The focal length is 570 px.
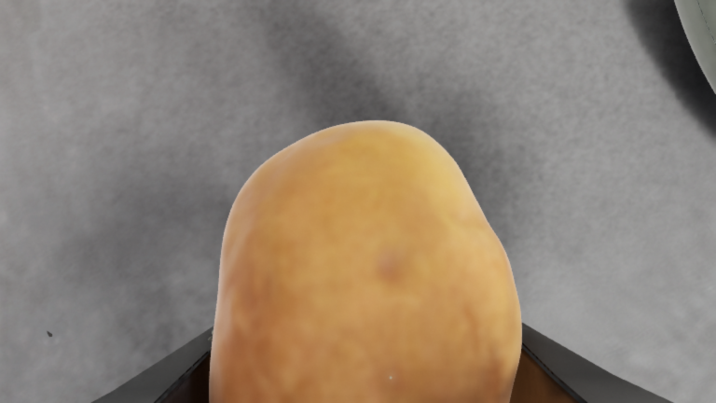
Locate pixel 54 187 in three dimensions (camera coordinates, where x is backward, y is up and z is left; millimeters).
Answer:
(-192, 5, 102)

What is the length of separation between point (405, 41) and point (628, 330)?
0.122 m

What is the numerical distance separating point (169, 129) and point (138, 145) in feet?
0.038

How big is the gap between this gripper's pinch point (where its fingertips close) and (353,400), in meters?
0.046

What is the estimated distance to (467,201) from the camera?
10.6cm

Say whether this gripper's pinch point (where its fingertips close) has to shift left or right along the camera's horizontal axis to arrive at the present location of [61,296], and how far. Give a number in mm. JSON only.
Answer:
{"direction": "left", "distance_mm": 98}

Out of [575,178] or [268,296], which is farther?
[575,178]

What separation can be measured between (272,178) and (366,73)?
0.099m

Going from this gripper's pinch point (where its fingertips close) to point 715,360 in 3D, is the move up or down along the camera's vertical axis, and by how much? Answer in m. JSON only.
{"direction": "down", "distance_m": 0.019}

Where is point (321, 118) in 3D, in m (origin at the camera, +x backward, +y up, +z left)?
(-0.194, 0.028, 0.013)

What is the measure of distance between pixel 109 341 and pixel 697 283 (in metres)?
0.194

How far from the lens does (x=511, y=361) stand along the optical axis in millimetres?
102

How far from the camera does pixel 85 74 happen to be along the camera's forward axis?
19.6 cm

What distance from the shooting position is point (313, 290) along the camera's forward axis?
93 millimetres

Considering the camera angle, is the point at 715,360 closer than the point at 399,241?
No

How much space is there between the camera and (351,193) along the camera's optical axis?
3.85 inches

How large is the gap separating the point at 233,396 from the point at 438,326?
3.6cm

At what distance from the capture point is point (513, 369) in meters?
0.104

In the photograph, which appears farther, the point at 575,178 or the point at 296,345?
the point at 575,178

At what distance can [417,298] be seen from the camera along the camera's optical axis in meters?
0.093

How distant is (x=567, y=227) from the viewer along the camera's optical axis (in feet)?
0.626

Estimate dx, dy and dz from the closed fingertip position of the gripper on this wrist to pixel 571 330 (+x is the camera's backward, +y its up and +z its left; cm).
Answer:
(-5.1, -1.0, -6.9)

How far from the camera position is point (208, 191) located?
19.2cm

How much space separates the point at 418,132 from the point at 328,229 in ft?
0.095

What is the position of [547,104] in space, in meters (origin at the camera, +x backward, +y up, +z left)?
(-0.195, 0.033, -0.065)
